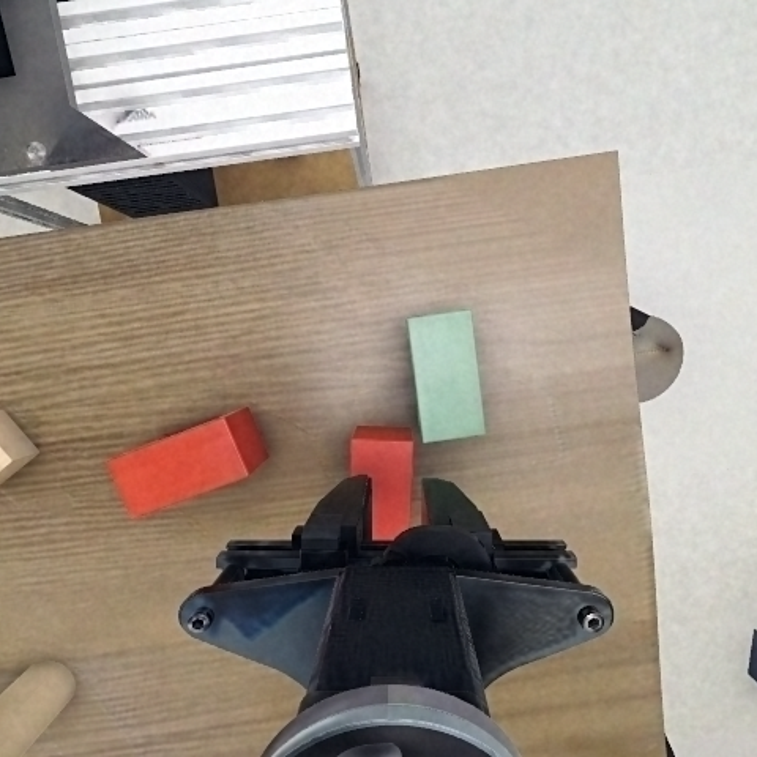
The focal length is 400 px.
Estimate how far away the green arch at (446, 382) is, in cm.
18.4
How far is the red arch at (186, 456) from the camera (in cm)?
19.0
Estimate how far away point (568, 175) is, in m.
0.207
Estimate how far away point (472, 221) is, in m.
0.209
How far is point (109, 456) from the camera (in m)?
0.220
